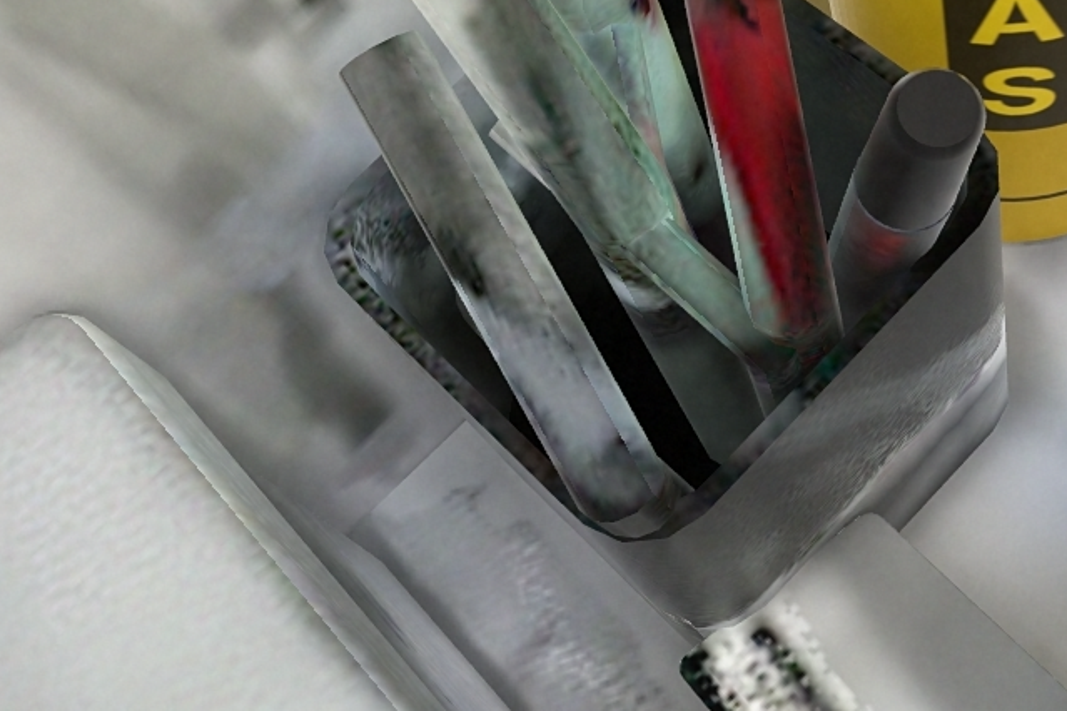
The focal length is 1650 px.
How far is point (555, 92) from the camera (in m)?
0.207
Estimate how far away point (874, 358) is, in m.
0.230
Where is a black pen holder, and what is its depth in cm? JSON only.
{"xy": [662, 267], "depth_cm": 22.0}
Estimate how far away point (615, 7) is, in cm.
21.8
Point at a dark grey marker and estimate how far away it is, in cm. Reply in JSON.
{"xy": [914, 157], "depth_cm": 18.7}
